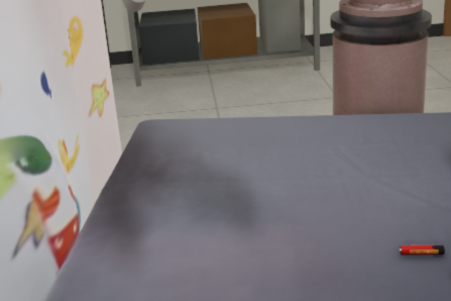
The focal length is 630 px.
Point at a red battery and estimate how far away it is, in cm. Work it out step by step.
Location: (423, 251)
Edges: (399, 250), (444, 250)
Apparent span = 444 - 399 = 45 px
Physical span ≈ 4.6 cm
Depth = focal length * physical span / apparent span = 630 * 4.6 / 45 = 64.4 cm
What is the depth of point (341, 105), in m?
1.094
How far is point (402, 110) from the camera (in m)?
1.051
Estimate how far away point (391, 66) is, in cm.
102.1
